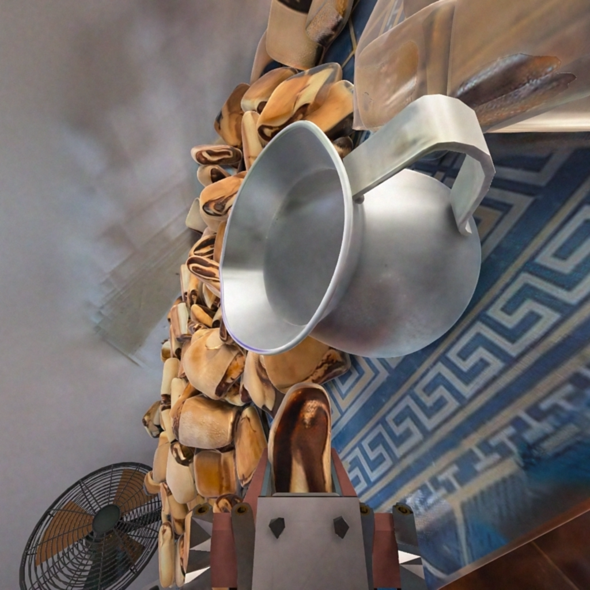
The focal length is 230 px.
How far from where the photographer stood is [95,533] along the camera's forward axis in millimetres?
829

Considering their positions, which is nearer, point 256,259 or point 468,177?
point 468,177

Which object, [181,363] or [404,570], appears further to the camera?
[181,363]

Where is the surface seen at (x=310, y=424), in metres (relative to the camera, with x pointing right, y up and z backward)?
(0.010, -0.084, -0.151)

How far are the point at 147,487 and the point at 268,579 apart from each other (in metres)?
1.168

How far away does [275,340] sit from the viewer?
0.156 metres

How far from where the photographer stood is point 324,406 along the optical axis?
15.7 centimetres

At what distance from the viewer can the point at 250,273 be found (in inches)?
8.81

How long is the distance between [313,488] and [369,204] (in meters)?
0.170

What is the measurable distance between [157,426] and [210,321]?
56.7cm

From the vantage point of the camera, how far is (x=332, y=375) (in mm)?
279

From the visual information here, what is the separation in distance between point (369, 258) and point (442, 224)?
0.056 m

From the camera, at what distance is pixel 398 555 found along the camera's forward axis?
8.9 centimetres

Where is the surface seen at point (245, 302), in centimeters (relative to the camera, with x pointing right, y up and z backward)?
(-4.3, -0.7, -20.3)

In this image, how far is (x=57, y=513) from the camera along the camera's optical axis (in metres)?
0.874

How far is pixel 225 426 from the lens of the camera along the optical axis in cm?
43.3

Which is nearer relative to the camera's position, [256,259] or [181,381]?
[256,259]
